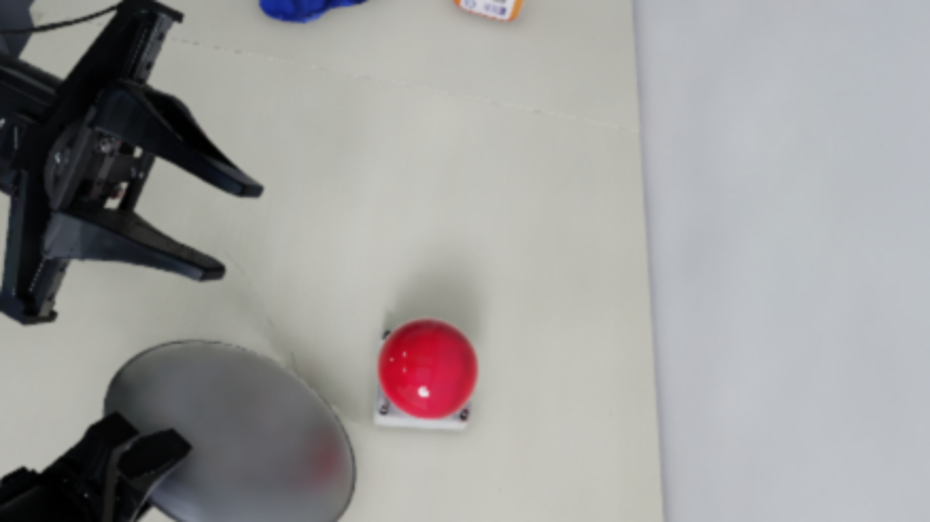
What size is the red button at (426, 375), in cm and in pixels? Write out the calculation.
Real size: about 9.7 cm
Endpoints: (425, 428), (429, 318)
Size in the image = sqrt((429 - 425)^2 + (428 - 318)^2) = 110 px
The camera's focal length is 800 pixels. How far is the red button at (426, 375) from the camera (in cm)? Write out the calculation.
Distance = focal length * real size / size in the image = 800 * 9.7 / 110 = 70.5 cm
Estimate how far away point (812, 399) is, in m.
0.528
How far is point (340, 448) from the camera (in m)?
0.642
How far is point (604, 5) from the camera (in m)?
1.094
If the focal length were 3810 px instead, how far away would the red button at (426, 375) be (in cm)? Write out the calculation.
Distance = focal length * real size / size in the image = 3810 * 9.7 / 110 = 336.0 cm
